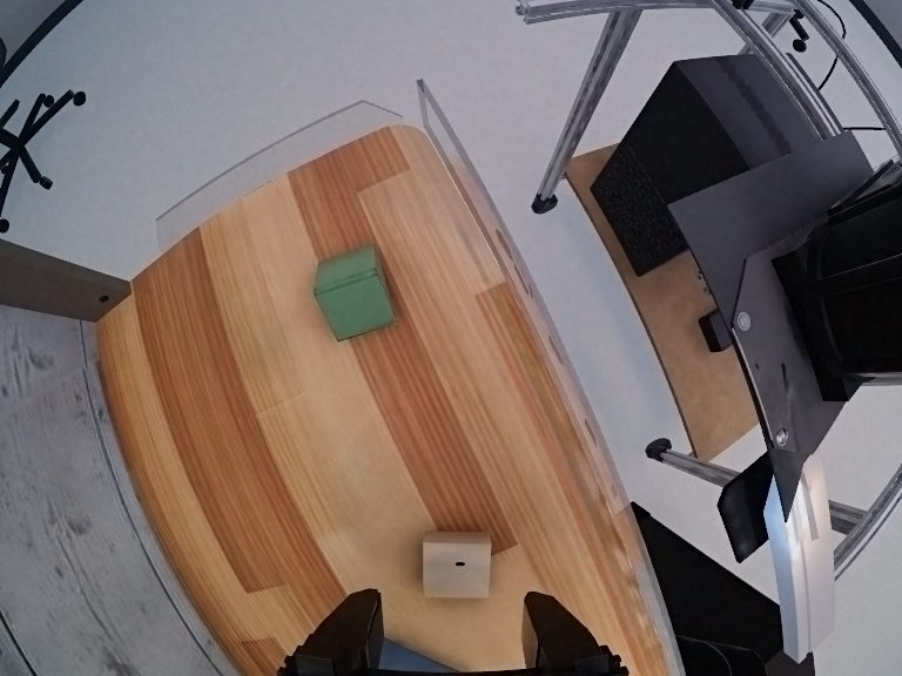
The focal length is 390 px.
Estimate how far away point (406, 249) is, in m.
0.181
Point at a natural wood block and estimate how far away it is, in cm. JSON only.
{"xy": [466, 555], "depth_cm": 15.3}
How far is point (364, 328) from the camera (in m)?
0.175
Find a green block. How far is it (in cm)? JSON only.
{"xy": [365, 303], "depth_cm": 16.7}
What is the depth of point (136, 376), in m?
0.178
